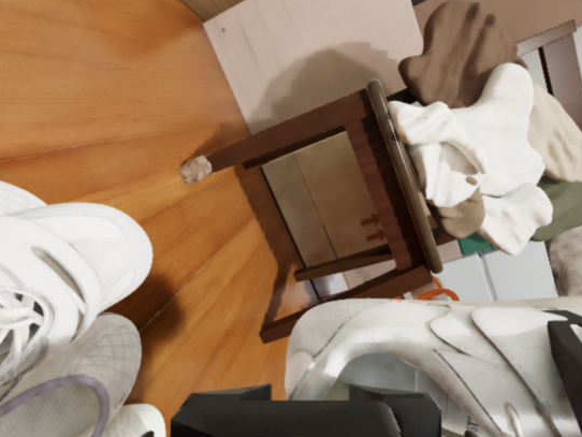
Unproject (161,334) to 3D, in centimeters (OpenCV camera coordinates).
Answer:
(-19.7, 17.7, 56.2)

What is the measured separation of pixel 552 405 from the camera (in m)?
0.138

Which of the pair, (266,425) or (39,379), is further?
(39,379)

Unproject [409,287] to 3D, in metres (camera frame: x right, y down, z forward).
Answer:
(0.241, 0.139, 0.720)

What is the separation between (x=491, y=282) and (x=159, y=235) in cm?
108.9

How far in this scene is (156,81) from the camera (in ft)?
2.623

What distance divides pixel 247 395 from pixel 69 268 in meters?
0.174

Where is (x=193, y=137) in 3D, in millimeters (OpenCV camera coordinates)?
(-226, -188, 866)

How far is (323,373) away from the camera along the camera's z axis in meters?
0.164

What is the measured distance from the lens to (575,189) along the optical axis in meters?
0.935

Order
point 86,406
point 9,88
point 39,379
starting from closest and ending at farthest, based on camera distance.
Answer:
point 39,379
point 86,406
point 9,88

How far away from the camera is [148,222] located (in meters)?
0.622

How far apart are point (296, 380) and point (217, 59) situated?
119.8 centimetres

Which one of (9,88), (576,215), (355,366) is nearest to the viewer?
(355,366)

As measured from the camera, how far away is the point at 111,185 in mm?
574

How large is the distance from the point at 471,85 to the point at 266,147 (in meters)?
0.472

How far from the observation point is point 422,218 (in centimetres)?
66.3

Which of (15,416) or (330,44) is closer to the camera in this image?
(15,416)

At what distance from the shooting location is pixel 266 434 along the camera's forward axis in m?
0.107

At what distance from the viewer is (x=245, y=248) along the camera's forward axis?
0.916m

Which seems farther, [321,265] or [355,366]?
[321,265]

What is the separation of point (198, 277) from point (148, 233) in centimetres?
13.4

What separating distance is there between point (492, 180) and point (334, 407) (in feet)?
2.582
